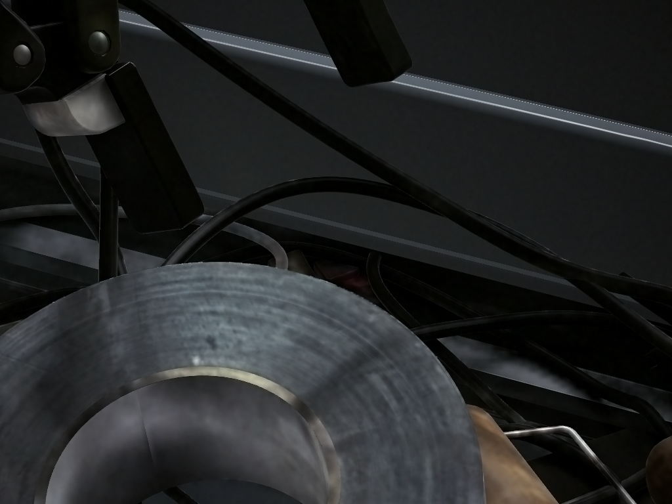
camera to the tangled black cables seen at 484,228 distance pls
0.86 metres
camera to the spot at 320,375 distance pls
0.72 metres
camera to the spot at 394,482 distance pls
0.70 metres
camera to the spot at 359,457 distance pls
0.71 metres
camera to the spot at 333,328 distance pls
0.73 metres
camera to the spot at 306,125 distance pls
0.86 metres
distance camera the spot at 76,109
0.56 metres
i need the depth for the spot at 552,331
0.88 metres
